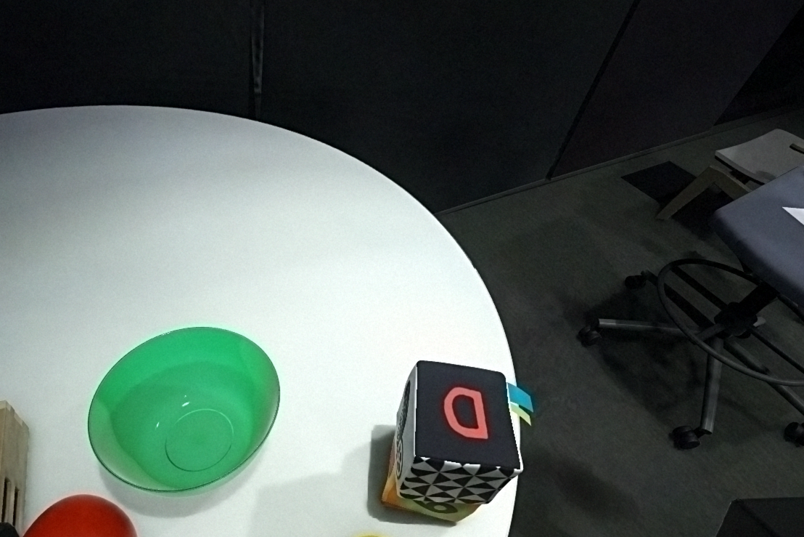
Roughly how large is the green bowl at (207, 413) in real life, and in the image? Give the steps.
Actual span ≈ 14.9 cm
Edges: (108, 372), (261, 448)
Apparent span = √((261 − 108)² + (448 − 372)²) = 171 px
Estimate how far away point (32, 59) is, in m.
0.896
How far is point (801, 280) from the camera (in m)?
1.086
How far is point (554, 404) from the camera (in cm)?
142.0
